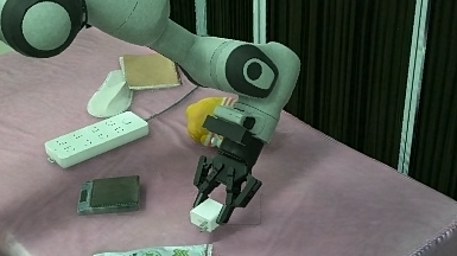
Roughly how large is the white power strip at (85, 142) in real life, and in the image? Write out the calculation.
True size ≈ 25.3 cm
Edges: (48, 158), (147, 118)
Apparent size = sqrt((147 - 48)^2 + (158 - 118)^2) = 107 px
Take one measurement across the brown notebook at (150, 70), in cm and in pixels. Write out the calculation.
True size ≈ 15.1 cm
Edges: (123, 72), (177, 70)
Apparent size = sqrt((177 - 123)^2 + (72 - 70)^2) = 54 px
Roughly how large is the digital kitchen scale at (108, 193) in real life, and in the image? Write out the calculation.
True size ≈ 12.5 cm
Edges: (79, 198), (140, 193)
Apparent size = sqrt((140 - 79)^2 + (198 - 193)^2) = 61 px
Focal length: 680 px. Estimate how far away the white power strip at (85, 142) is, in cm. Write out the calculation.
Depth = focal length * true size / apparent size = 680 * 25.3 / 107 = 160.8 cm
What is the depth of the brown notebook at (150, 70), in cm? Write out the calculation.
Depth = focal length * true size / apparent size = 680 * 15.1 / 54 = 190.1 cm
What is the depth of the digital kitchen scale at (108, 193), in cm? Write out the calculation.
Depth = focal length * true size / apparent size = 680 * 12.5 / 61 = 139.3 cm
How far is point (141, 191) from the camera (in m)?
1.406
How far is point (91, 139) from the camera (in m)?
1.541
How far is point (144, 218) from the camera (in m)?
1.325
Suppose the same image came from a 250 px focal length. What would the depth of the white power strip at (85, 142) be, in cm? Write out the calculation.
Depth = focal length * true size / apparent size = 250 * 25.3 / 107 = 59.1 cm
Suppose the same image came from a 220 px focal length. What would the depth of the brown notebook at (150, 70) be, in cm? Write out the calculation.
Depth = focal length * true size / apparent size = 220 * 15.1 / 54 = 61.5 cm
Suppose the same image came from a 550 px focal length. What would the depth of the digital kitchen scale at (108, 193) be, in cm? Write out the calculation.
Depth = focal length * true size / apparent size = 550 * 12.5 / 61 = 112.7 cm
